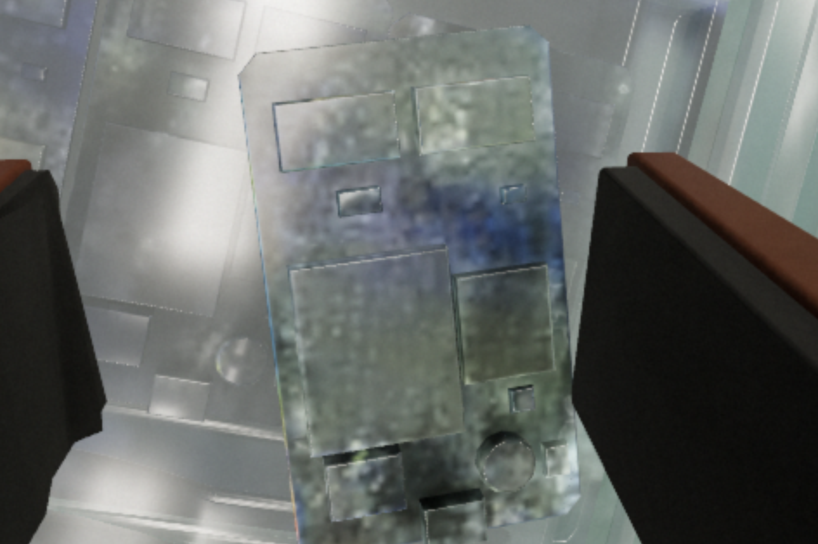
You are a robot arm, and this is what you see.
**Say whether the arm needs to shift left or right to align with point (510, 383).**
right

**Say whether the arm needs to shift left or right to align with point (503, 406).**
right

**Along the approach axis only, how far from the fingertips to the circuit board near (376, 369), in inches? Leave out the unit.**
0.4

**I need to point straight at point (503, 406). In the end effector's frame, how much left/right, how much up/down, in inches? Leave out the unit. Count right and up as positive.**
0.8, -0.9

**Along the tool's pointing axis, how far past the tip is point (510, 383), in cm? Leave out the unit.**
1.2

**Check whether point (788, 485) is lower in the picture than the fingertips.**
Yep.

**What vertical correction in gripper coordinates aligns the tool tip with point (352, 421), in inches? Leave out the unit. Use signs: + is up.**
-0.8

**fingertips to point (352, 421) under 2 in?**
Yep.

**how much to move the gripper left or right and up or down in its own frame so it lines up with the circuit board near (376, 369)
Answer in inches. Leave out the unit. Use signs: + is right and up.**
0.2, -0.6

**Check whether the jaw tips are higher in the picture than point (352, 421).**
Yep.

